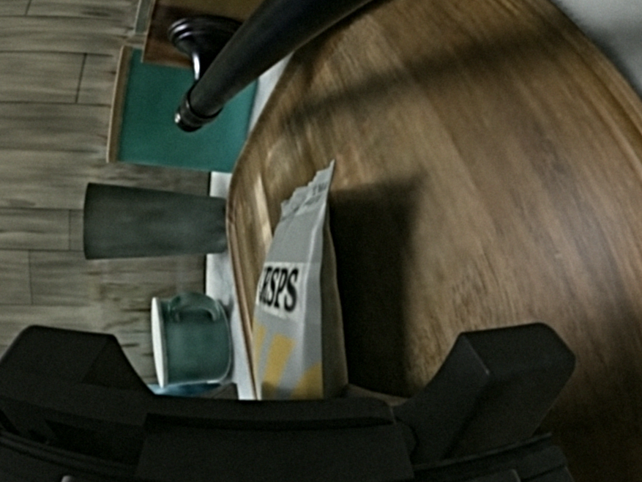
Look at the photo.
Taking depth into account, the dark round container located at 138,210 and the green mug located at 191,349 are 6 inches apart.
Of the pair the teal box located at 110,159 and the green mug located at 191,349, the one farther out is the green mug.
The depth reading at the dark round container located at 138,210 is 13 inches.
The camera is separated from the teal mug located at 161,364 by 14 inches.
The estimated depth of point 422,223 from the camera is 6 inches.
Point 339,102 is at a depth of 8 inches.
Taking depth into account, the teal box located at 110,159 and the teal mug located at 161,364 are 9 inches apart.
